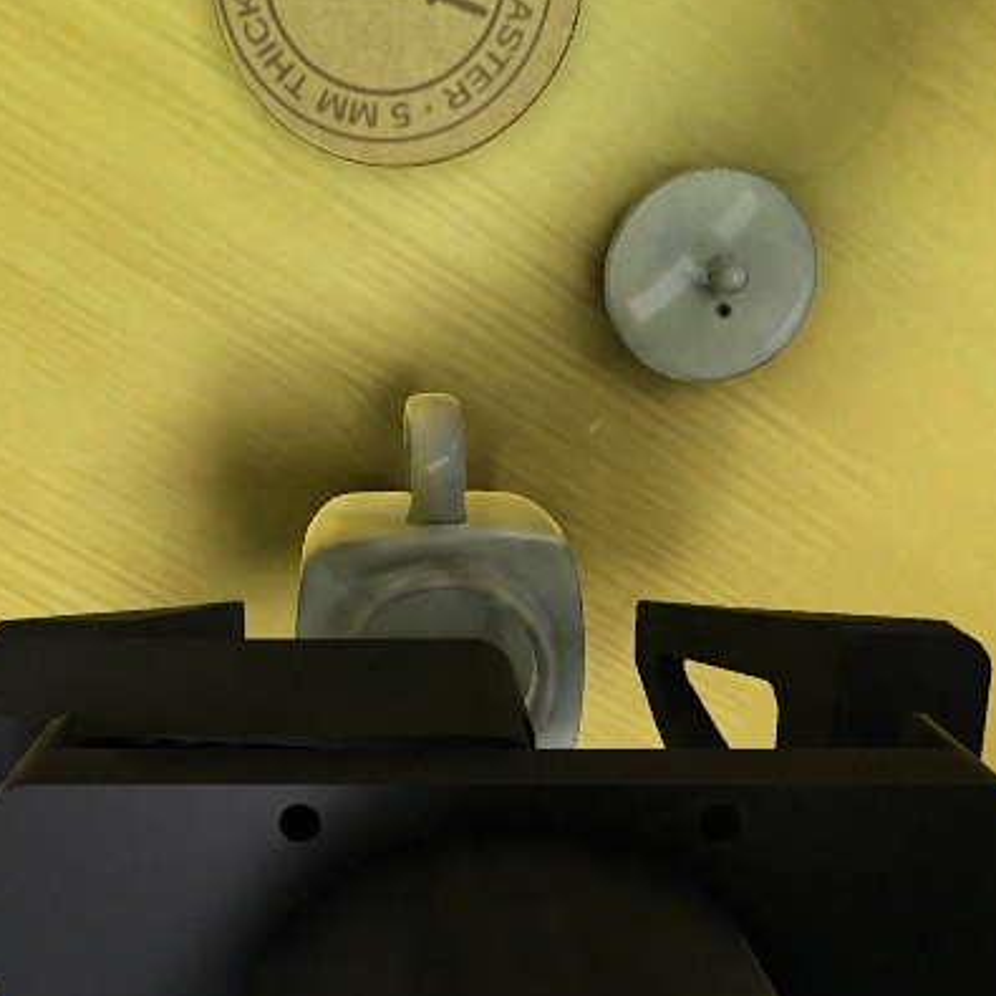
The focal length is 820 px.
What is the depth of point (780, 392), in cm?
22.9
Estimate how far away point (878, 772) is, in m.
0.079
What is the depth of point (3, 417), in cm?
22.7
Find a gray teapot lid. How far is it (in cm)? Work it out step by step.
Location: (679, 303)
Edge pixels: (633, 352), (788, 197)
Apparent size = √((788 − 633)² + (352 − 197)²) = 219 px
Real size ≈ 5.5 cm
Depth = focal length × real size ÷ apparent size = 820 × 5.5 ÷ 219 = 20.6 cm
